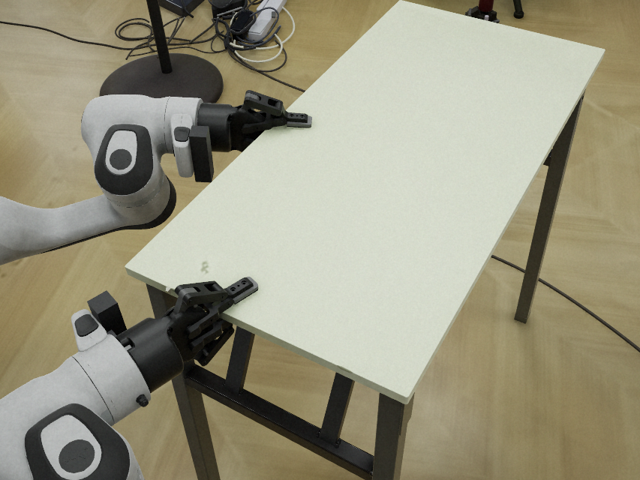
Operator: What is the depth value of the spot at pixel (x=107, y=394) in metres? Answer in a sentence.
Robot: The spot at pixel (x=107, y=394) is at a depth of 0.75m.
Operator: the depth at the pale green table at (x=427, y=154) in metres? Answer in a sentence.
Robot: The pale green table at (x=427, y=154) lies at roughly 1.04m from the camera.
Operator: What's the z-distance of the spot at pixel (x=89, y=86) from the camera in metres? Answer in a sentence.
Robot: From where the picture was taken, the spot at pixel (x=89, y=86) is about 2.56m away.
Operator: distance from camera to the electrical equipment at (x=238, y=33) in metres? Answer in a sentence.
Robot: Judging by eye, the electrical equipment at (x=238, y=33) is 2.68m from the camera.
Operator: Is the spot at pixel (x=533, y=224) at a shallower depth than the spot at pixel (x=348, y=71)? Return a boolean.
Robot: False
